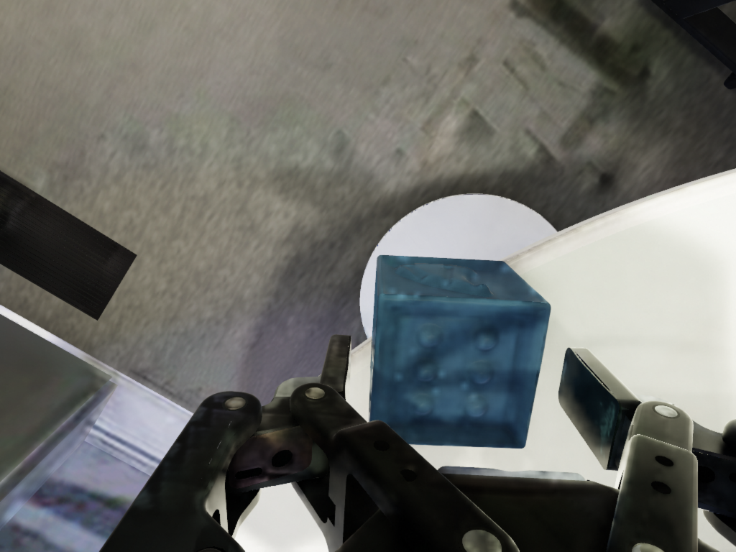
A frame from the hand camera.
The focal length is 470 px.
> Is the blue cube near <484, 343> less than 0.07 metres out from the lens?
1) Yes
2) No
2)
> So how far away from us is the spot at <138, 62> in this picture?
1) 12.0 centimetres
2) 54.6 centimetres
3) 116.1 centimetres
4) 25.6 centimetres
3)
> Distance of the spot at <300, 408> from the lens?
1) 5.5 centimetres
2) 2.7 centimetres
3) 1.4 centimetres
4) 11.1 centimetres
4)
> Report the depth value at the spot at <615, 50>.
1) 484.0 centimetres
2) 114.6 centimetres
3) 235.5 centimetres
2)
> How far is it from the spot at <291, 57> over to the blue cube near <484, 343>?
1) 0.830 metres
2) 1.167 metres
2)
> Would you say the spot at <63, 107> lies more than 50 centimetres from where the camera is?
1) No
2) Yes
2)
